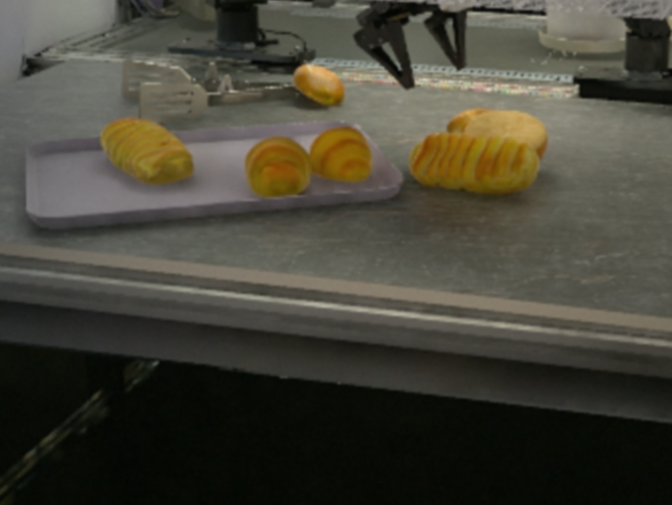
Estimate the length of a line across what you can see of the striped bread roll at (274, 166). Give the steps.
Actual size ~ 6.7 cm
Edge pixels: (245, 166), (311, 166)
Size in the image = 311 - 245 = 66 px
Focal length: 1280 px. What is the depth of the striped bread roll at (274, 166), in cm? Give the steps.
Depth = focal length * actual size / size in the image = 1280 * 6.7 / 66 = 129.9 cm
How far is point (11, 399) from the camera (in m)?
2.482
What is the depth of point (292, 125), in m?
1.551
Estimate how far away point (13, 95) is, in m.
1.708
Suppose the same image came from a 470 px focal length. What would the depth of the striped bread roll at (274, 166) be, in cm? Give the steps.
Depth = focal length * actual size / size in the image = 470 * 6.7 / 66 = 47.7 cm
